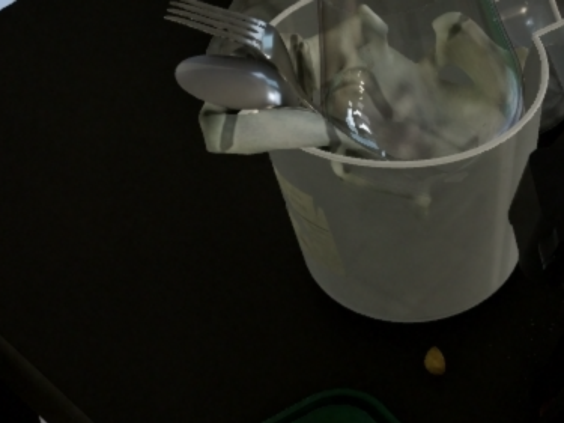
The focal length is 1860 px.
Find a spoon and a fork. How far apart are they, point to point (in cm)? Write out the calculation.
Spoon: pixel (221, 80), depth ~ 80.7 cm
Fork: pixel (269, 47), depth ~ 83.4 cm
Gap in the image plane ~ 2.7 cm
Depth gap = 83.4 - 80.7 = 2.7 cm
Total distance = sqrt(gap in the image plane**2 + depth gap**2) = sqrt(2.7**2 + 2.7**2) = 3.8 cm
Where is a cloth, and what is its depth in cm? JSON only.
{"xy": [319, 134], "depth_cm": 79.0}
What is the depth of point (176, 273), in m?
0.919
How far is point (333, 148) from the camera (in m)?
0.788
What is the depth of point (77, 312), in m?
0.908
